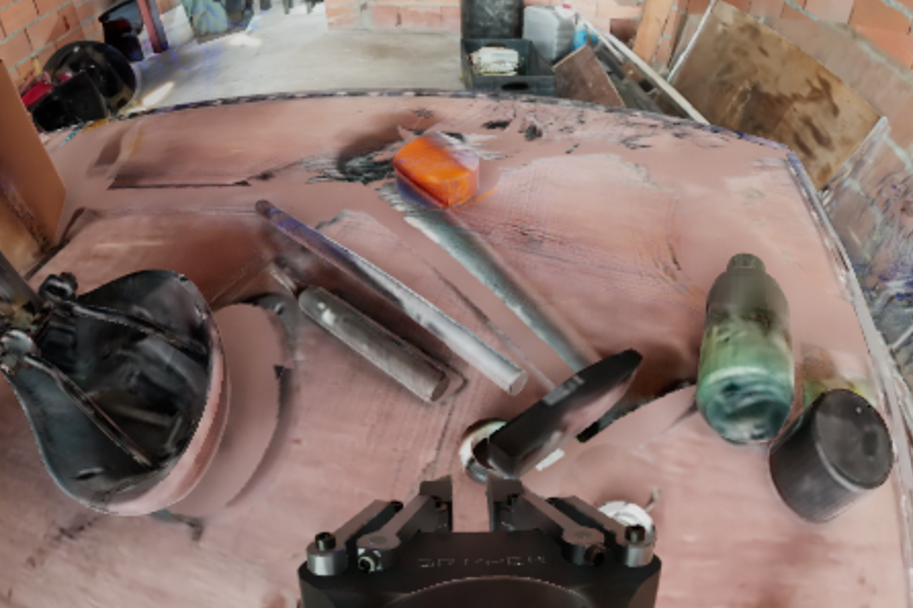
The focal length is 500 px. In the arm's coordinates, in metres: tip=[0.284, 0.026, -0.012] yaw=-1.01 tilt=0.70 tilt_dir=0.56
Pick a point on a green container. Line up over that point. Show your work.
Green container: pixel (758, 308)
Spot straight below the gripper: (466, 496)
Error right in the picture ≈ 0.174 m
Error up in the picture ≈ 0.084 m
Picture right, in the arm's axes = (cos(yaw), sin(yaw)) = (cos(-1.01), sin(-1.01)) = (0.532, -0.847)
Picture up, in the arm's axes = (-sin(yaw), cos(yaw)) = (0.847, 0.532)
Move = error right * picture right + error up * picture up = 0.174 * (0.532, -0.847) + 0.084 * (0.847, 0.532) = (0.164, -0.103) m
Goal = tip + move = (0.284, 0.026) + (0.164, -0.103) = (0.448, -0.077) m
Length of the move = sqrt(0.164^2 + (-0.103)^2) = 0.194 m
Lined up already (within 0.02 m)? 0.194 >= 0.02, so no
